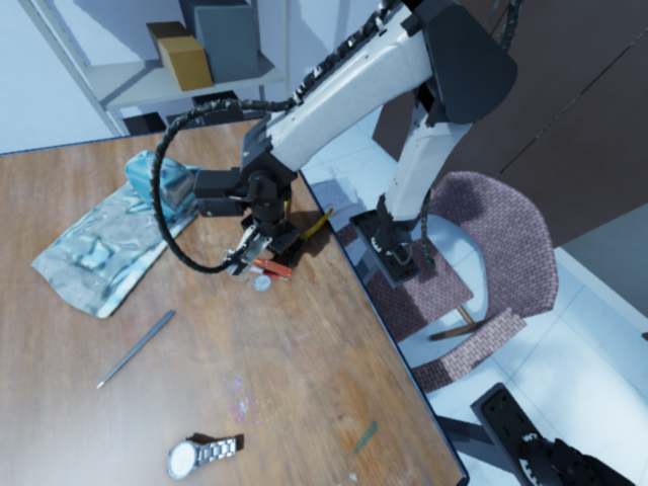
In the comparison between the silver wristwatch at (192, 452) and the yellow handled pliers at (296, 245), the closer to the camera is the silver wristwatch.
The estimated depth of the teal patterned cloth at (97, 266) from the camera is 454 millimetres.
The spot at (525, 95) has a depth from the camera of 1120 millimetres.
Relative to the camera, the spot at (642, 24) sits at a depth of 801 millimetres.
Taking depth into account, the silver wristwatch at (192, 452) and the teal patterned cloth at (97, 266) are 383 millimetres apart.
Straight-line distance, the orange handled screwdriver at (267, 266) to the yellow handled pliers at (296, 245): 81 millimetres.
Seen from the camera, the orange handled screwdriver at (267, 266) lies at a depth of 506 millimetres.
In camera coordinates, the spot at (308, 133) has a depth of 261 millimetres.
